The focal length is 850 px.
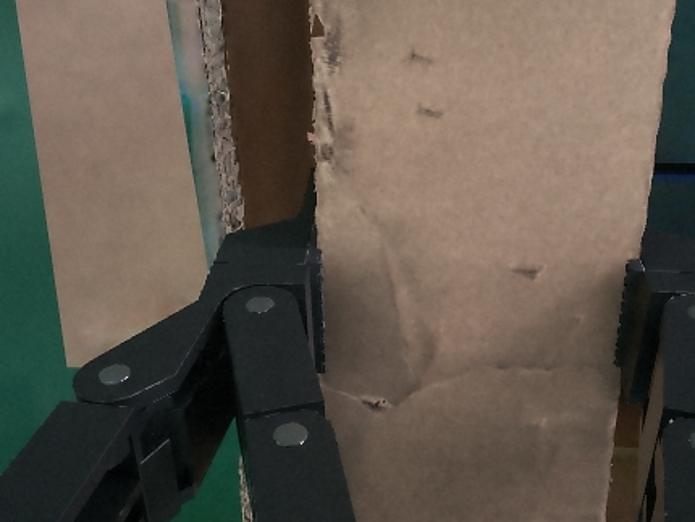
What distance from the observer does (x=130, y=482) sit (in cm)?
10.6

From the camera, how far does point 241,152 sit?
0.805 feet

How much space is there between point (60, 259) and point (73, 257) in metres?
0.017

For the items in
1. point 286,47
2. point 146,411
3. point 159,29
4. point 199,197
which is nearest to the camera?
point 146,411

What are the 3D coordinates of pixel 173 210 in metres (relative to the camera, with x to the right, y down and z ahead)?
(-0.210, -0.061, 1.047)

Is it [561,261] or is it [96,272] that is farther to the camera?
[96,272]

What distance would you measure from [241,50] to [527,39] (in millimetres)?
144

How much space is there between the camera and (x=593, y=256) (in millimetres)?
129

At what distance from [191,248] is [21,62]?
0.366 meters

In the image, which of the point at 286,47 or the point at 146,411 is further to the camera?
the point at 286,47

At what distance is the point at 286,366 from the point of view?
0.108 metres

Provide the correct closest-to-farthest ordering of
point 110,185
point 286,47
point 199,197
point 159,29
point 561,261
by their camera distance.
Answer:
point 561,261
point 199,197
point 286,47
point 159,29
point 110,185

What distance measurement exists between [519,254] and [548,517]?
50 mm

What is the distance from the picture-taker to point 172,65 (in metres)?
0.983

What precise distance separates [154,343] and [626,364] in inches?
2.86

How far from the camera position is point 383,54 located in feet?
0.392

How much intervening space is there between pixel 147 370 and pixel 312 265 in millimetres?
32

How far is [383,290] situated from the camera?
13.3 centimetres

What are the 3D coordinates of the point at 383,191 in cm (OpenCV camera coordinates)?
(0.5, -1.0, 12.7)

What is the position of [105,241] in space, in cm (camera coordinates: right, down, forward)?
(-29.6, -2.4, 106.9)

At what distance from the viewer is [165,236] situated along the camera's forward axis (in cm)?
106.0

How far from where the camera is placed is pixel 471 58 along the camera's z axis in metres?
0.119

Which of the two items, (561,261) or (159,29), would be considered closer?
(561,261)
